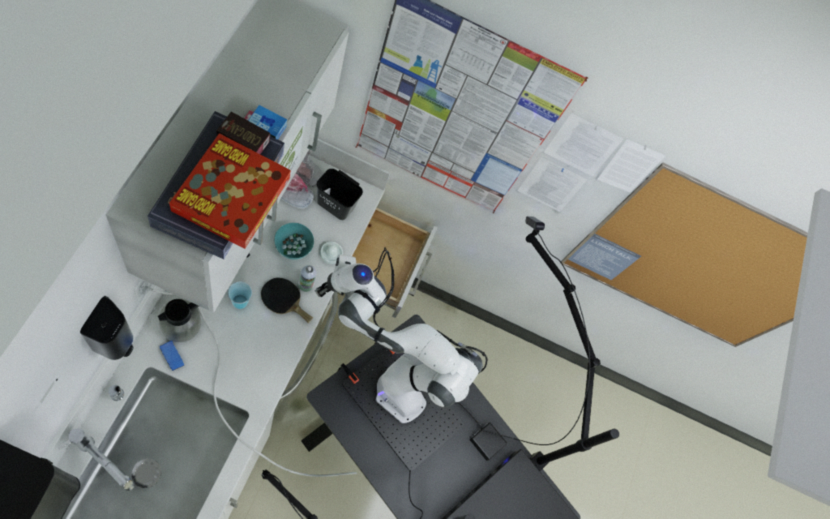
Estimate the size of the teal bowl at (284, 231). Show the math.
Physical size ≈ 16.3 cm
Opposite edges: (280, 254), (307, 227)
Apparent size = √((307 − 280)² + (254 − 227)²) = 38 px
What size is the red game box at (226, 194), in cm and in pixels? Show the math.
Physical size ≈ 27.3 cm
Opposite edges: (205, 228), (254, 151)
Apparent size = √((254 − 205)² + (228 − 151)²) = 91 px
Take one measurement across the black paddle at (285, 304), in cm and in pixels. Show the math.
Physical size ≈ 13.8 cm
Opposite edges: (276, 313), (299, 291)
Apparent size = √((299 − 276)² + (313 − 291)²) = 32 px
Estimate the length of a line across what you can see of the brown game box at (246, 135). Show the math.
Physical size ≈ 14.3 cm
Opposite edges: (222, 122), (265, 146)
Apparent size = √((265 − 222)² + (146 − 122)²) = 49 px
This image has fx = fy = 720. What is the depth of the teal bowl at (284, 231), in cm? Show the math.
Depth = focal length × physical size ÷ apparent size = 720 × 16.3 ÷ 38 = 308.8 cm
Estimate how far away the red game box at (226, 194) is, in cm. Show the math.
Depth = focal length × physical size ÷ apparent size = 720 × 27.3 ÷ 91 = 216.0 cm
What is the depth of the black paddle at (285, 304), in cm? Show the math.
Depth = focal length × physical size ÷ apparent size = 720 × 13.8 ÷ 32 = 310.5 cm
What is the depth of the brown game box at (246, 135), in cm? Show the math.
Depth = focal length × physical size ÷ apparent size = 720 × 14.3 ÷ 49 = 210.1 cm
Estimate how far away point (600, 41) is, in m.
2.185
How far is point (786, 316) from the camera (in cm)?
299.7
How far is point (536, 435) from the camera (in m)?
3.990
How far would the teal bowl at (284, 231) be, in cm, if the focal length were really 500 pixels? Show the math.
Depth = focal length × physical size ÷ apparent size = 500 × 16.3 ÷ 38 = 214.5 cm
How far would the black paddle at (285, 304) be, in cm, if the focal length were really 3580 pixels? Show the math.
Depth = focal length × physical size ÷ apparent size = 3580 × 13.8 ÷ 32 = 1543.9 cm
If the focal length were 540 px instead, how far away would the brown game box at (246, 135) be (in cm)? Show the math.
Depth = focal length × physical size ÷ apparent size = 540 × 14.3 ÷ 49 = 157.6 cm
